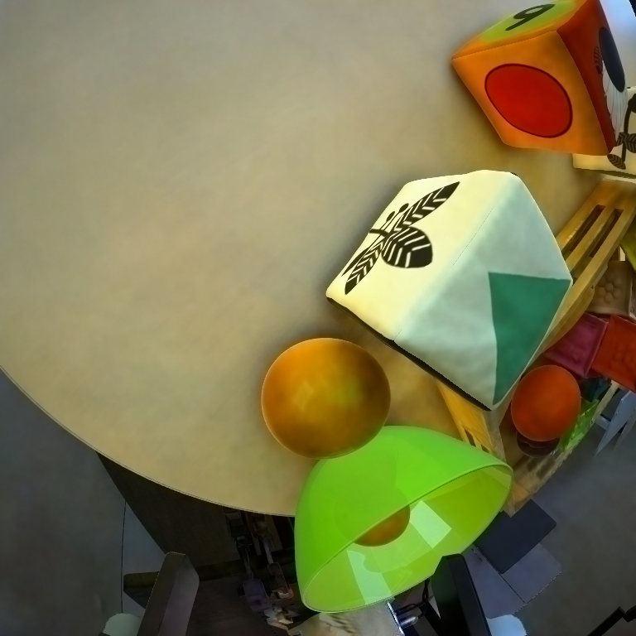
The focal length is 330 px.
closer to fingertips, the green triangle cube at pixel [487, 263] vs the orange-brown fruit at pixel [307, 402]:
orange-brown fruit
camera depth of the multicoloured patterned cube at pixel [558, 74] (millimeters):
97
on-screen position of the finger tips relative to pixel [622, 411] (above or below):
below
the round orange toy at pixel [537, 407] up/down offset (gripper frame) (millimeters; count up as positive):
-32
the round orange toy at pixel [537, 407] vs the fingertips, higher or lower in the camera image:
higher
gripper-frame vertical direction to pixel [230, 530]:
down
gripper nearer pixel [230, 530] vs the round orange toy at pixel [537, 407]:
round orange toy at pixel [537, 407]
